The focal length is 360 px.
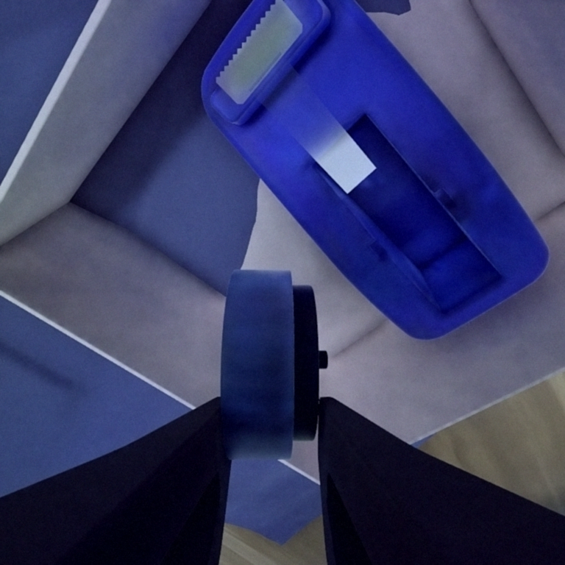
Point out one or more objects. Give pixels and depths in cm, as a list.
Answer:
- tape roll (264, 343): 6.3 cm
- blue tape dispenser (348, 78): 10.1 cm

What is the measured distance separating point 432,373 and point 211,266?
0.351 ft

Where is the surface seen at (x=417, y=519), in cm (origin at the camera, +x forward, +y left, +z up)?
(2.6, -1.0, -1.7)

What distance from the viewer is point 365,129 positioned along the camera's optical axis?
116mm

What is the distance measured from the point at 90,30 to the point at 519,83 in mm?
135

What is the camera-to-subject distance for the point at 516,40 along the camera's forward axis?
0.108m

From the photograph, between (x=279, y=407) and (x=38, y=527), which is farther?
(x=279, y=407)

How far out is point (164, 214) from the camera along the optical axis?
0.513ft

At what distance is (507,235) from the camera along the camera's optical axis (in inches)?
4.02

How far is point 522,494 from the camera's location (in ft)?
0.907

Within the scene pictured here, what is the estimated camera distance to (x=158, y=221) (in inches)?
6.22

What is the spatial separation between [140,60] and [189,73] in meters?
0.031

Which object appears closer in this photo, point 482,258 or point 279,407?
point 279,407

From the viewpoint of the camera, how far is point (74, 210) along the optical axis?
143 millimetres

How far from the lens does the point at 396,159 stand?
121 mm

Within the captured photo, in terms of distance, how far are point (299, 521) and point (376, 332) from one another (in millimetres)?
217

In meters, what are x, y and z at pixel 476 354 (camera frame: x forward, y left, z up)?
(0.134, -0.072, -0.027)

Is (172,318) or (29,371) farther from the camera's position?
(29,371)
